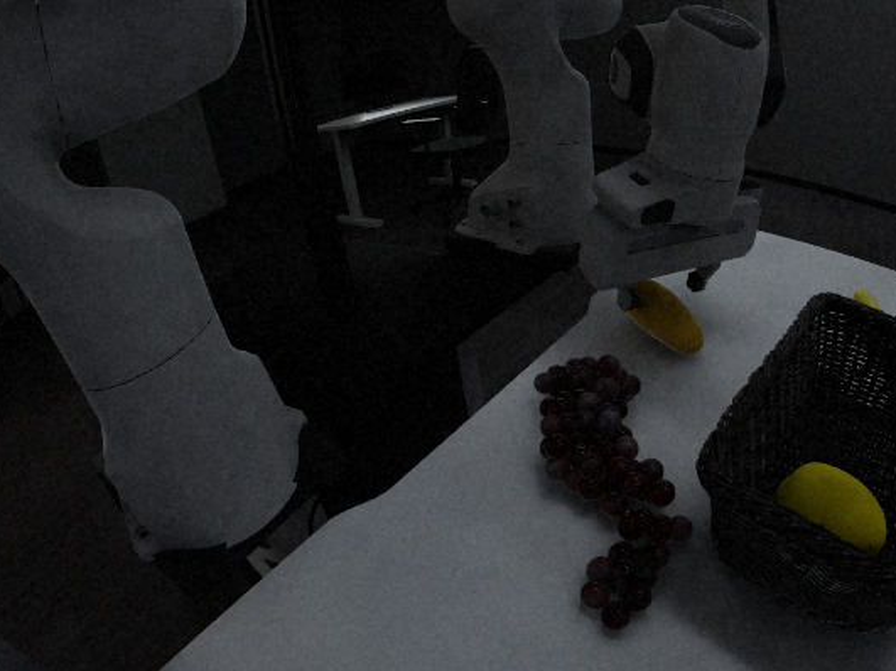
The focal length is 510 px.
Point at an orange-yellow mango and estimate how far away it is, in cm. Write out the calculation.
Pixel: (689, 339)
Edge pixels: (649, 334), (682, 301)
Apparent size = √((682 - 649)² + (334 - 301)²) = 47 px
Actual size ≈ 4.8 cm
Distance from the camera = focal length × actual size / apparent size = 510 × 4.8 / 47 = 52.1 cm
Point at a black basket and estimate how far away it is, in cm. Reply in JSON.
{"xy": [876, 585], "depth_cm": 19.1}
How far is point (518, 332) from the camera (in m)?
2.00
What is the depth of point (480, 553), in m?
0.35
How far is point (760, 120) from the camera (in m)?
0.40
